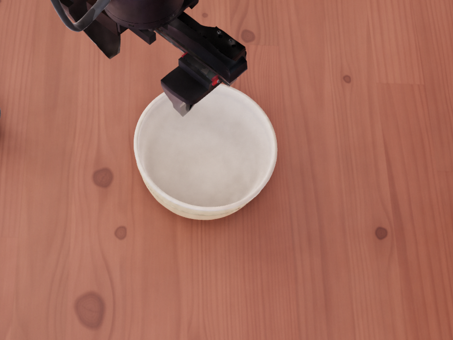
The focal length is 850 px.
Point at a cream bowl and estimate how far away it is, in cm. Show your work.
Location: (224, 125)
Edges: (136, 163), (276, 143)
Apparent size = sqrt((276 - 136)**2 + (163 - 143)**2) = 141 px
Physical size ~ 11.5 cm
Depth = focal length * physical size / apparent size = 850 * 11.5 / 141 = 69.3 cm
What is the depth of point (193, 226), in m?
0.72
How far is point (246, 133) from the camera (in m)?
0.73
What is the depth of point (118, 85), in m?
0.77
